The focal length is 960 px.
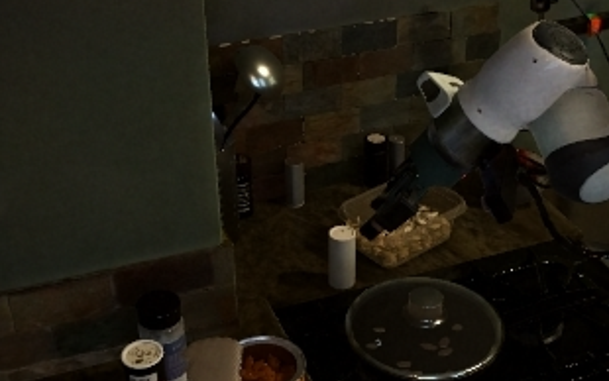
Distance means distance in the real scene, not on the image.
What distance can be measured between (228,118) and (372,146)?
270 millimetres

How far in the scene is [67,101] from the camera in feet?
2.912

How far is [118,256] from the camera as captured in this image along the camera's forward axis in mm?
989

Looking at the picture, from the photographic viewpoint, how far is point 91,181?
3.073 ft

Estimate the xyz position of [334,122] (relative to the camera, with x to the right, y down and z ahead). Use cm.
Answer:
(5.1, -11.4, 160.5)

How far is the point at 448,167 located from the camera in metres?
1.127

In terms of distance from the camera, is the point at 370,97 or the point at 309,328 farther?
the point at 370,97

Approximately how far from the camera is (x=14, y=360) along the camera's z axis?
3.296 ft

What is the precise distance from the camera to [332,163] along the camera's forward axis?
5.405 ft

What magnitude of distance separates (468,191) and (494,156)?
21.23 inches

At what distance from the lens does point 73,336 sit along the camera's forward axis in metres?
1.014

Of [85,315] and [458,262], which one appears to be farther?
[458,262]

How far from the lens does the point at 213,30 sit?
1455mm

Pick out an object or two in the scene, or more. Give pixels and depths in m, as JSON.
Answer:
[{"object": "white shaker", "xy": [340, 254], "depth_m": 1.383}, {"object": "glass pan lid", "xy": [397, 340], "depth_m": 1.147}, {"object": "steel ladle", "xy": [262, 79], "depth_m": 1.405}]

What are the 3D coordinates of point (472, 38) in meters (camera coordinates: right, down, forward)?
(0.287, -0.260, 1.622)

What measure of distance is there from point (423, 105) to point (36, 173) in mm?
881

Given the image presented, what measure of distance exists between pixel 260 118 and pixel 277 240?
0.653 ft

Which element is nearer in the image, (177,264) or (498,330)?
(177,264)
